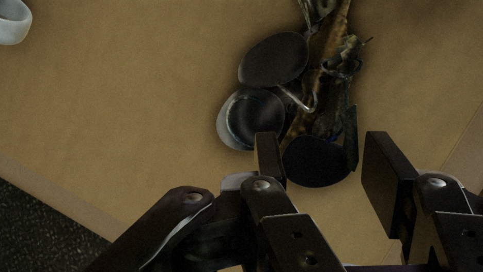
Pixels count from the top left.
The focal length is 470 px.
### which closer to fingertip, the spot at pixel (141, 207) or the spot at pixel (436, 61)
spot at pixel (436, 61)

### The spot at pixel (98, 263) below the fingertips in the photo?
yes

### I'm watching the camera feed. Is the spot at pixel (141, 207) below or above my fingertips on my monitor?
below

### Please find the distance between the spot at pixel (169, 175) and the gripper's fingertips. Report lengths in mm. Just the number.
119

